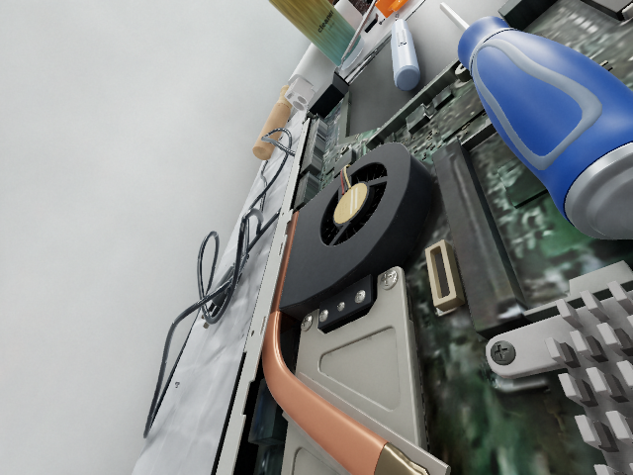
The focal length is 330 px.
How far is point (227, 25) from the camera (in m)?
0.62
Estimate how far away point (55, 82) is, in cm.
36.8
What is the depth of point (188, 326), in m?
0.35
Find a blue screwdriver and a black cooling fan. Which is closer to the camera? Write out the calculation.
Blue screwdriver: pixel (587, 125), depth ≈ 5.1 cm
Black cooling fan: pixel (327, 264), depth ≈ 11.2 cm
Depths: 5.1 < 11.2
Answer: blue screwdriver
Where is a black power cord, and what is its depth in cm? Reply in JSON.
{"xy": [222, 287], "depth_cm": 19.3}
